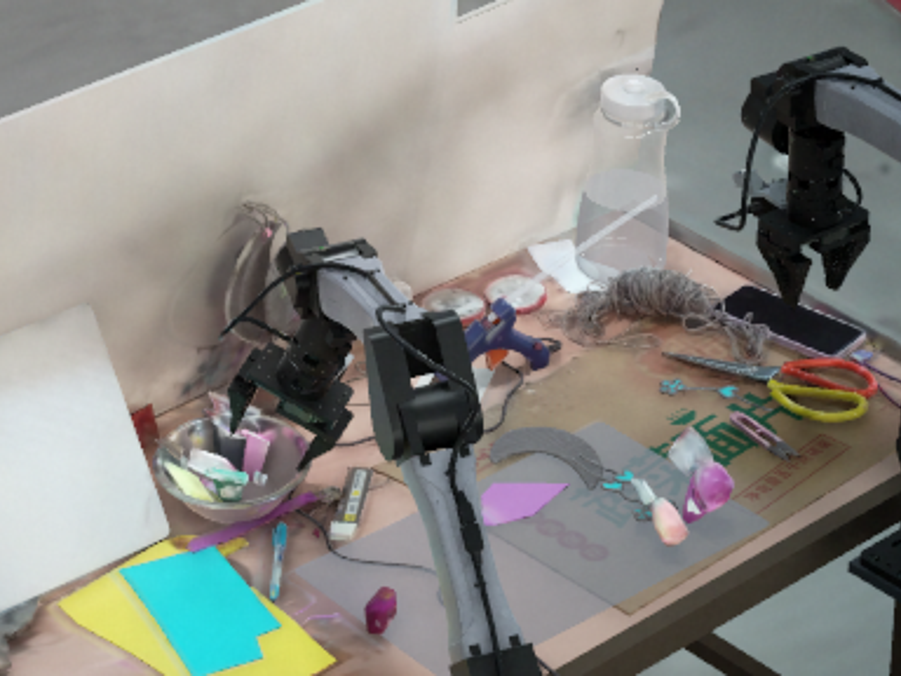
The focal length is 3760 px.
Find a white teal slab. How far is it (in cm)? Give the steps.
Location: (219, 465)
Opposite edges: (190, 457), (241, 491)
Size in pixels = sqrt((241 - 190)**2 + (491 - 457)**2) = 61 px
Physical size ~ 6.4 cm
Distance from the camera = focal length * physical size / size in pixels = 3760 * 6.4 / 61 = 394.5 cm
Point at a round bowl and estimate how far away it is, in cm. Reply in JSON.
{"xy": [280, 475], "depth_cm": 398.6}
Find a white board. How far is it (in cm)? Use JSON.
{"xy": [22, 510], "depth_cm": 382.4}
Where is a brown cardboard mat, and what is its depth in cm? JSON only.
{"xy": [834, 454], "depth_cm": 401.1}
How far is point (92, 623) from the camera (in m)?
3.796
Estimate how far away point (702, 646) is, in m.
4.542
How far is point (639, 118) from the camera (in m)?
4.195
